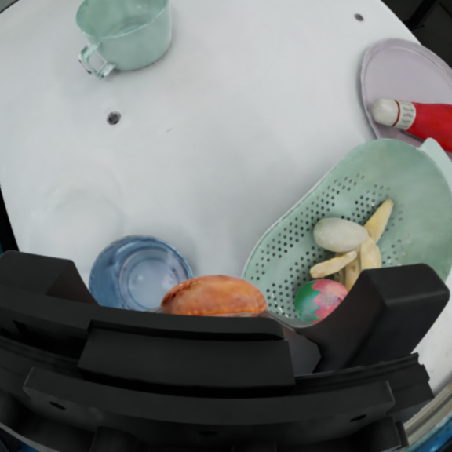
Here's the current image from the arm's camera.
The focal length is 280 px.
Across and up/down, how far is the green mug from where the TCP is pointing in cm? No need to be exact.
Left 16 cm, up 20 cm
What lateral correction lines the TCP up with the green strainer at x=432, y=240 in cm? No need to be exact.
Right 25 cm
Along the approach axis only, how far from the fingertips to the green strainer in cm? No need to be exact.
Around 10 cm
